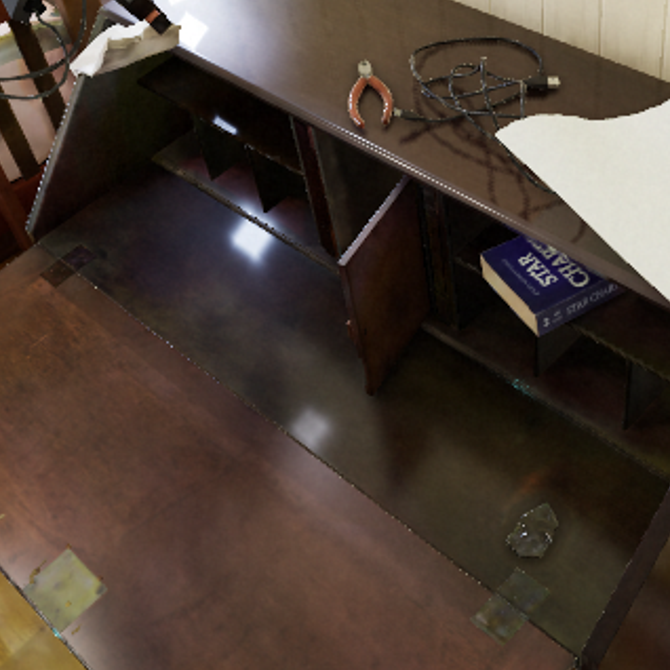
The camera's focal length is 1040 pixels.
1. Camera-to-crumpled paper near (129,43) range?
About 4.1 feet
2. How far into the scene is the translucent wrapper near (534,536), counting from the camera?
About 3.6 feet
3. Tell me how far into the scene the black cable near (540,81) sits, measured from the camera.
About 3.8 feet
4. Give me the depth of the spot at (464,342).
About 4.2 feet
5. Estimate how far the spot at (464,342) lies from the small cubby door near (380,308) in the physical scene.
About 0.5 feet
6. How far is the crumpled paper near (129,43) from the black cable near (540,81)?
About 1.6 feet
